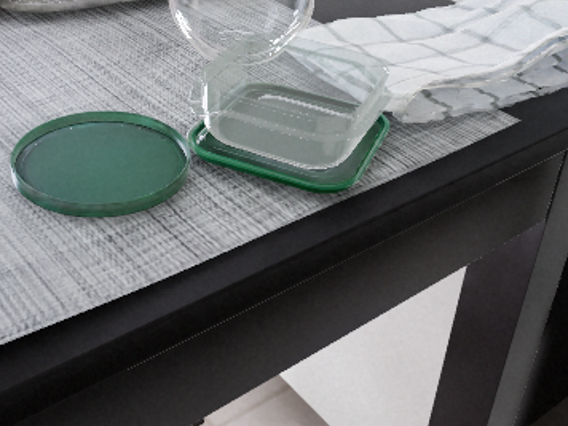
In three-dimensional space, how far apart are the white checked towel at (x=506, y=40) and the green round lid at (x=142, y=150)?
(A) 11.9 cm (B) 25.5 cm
(B) 25.5 cm
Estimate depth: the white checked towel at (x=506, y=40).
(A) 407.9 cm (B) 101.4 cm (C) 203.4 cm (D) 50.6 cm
(D) 50.6 cm
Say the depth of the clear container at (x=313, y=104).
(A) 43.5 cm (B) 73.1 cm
(A) 43.5 cm
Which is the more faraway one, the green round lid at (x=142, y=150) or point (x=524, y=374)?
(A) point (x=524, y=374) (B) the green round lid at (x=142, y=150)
(A) point (x=524, y=374)
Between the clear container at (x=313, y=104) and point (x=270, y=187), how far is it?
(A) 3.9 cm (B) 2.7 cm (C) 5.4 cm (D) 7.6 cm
(D) 7.6 cm
